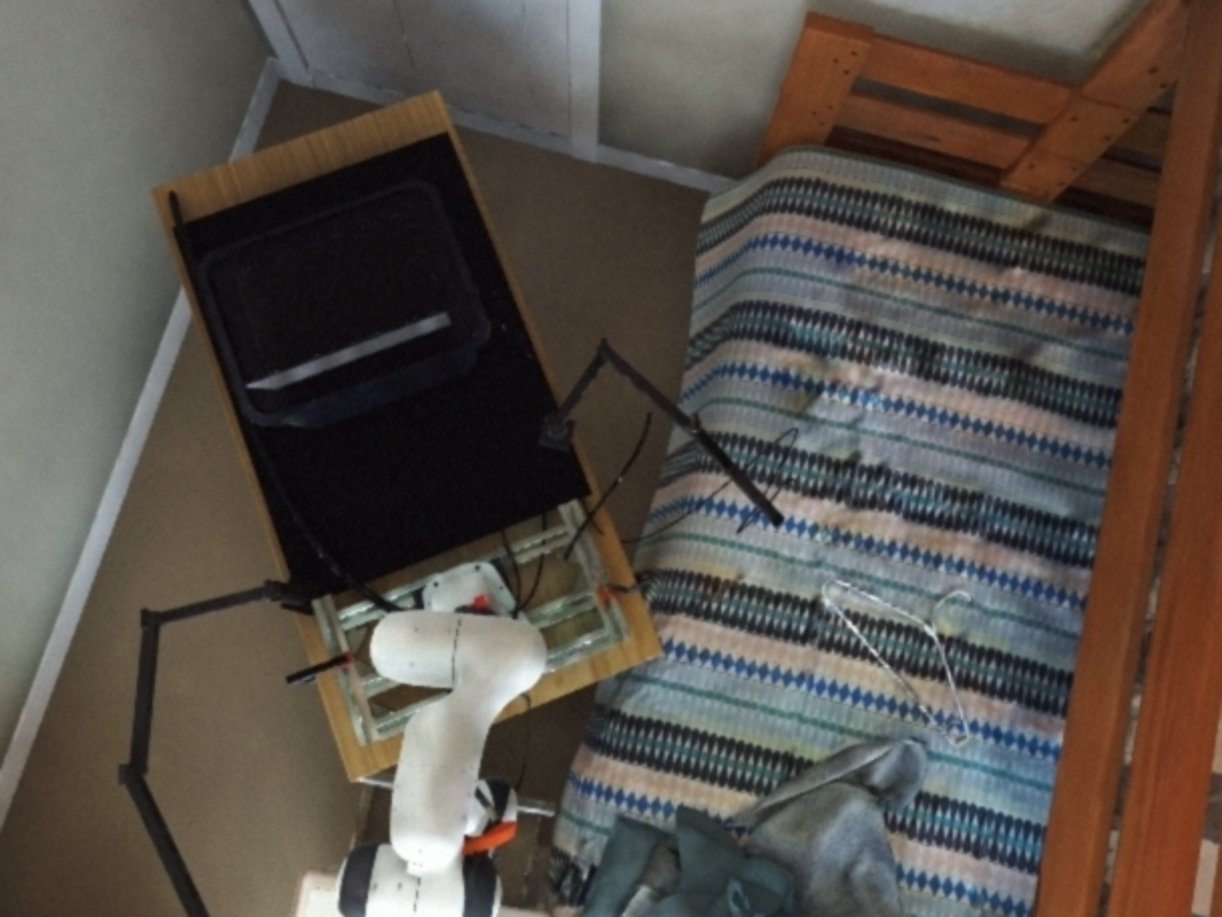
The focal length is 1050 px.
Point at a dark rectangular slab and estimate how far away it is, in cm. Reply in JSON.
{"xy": [366, 296], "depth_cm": 181.1}
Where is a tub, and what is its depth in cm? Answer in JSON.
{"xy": [344, 395], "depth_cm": 178.4}
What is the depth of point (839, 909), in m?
1.994
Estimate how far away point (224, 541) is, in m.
2.762
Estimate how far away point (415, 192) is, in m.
1.868
